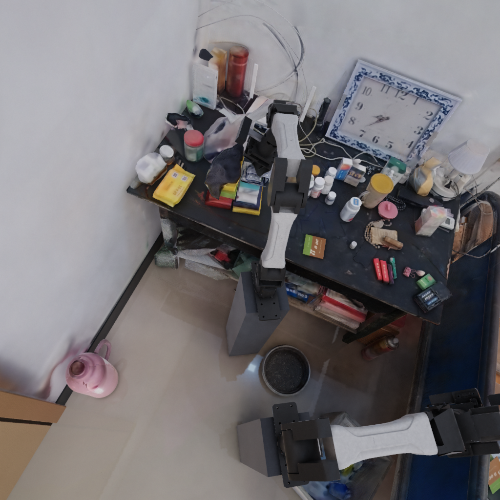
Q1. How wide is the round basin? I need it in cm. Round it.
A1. 23

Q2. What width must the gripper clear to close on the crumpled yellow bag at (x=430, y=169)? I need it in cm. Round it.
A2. 8

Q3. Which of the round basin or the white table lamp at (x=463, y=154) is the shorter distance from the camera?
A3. white table lamp

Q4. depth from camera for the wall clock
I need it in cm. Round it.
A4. 141

